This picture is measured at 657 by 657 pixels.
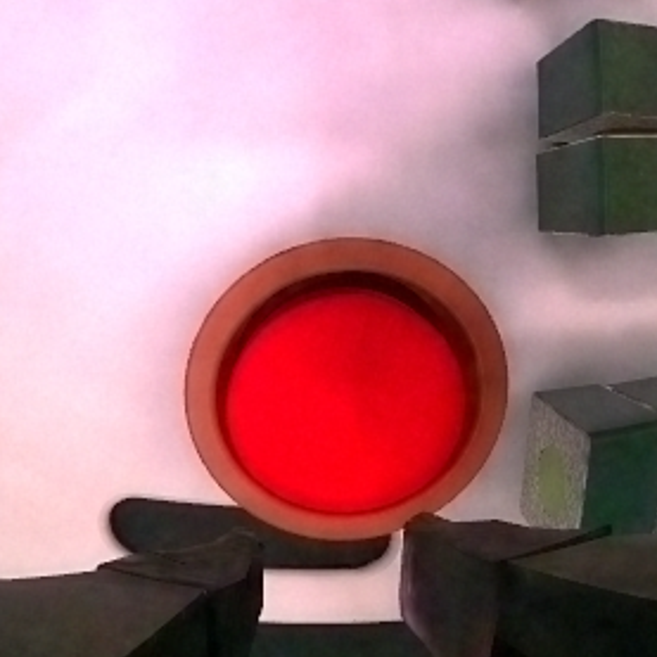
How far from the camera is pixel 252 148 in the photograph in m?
0.134

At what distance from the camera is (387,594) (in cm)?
15.9

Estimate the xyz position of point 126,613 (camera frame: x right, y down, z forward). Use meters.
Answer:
(-0.014, 0.022, 0.037)

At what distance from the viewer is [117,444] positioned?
5.82 inches

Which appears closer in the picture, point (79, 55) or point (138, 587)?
point (138, 587)

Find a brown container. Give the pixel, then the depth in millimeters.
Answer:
(487, 380), 115 millimeters

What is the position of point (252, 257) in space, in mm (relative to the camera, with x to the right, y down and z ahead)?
(-19, -18, 139)

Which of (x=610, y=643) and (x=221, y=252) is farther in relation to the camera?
(x=221, y=252)

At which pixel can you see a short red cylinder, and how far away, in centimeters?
(373,411), 11.8 centimeters

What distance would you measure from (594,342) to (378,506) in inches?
2.95

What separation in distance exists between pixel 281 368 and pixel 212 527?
73 mm

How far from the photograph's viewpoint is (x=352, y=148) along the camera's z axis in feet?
0.443

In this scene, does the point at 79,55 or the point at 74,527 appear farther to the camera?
the point at 74,527

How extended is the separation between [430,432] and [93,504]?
3.87 inches

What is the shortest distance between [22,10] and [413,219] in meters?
0.126

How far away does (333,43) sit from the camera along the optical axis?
5.10 inches

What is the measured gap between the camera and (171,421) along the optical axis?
0.147 meters

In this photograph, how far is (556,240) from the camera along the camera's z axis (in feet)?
0.464

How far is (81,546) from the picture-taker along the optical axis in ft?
0.506
